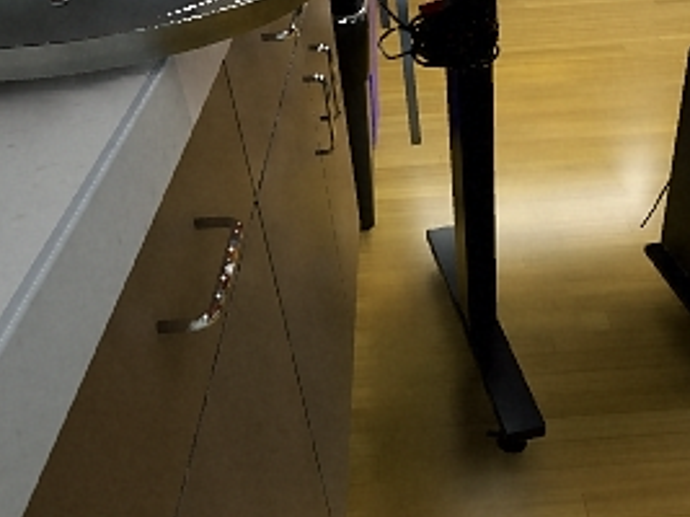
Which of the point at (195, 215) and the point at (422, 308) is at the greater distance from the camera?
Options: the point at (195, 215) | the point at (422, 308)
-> the point at (422, 308)
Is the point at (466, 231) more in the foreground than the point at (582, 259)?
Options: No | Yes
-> Yes
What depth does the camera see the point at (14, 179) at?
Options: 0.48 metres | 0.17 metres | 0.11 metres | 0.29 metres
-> 0.29 metres
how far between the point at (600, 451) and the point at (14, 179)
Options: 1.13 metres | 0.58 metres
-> 1.13 metres
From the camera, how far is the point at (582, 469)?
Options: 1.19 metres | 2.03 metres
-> 1.19 metres
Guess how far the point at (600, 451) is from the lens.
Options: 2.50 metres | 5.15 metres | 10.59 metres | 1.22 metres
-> 1.22 metres
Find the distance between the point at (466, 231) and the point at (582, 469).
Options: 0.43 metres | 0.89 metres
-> 0.43 metres
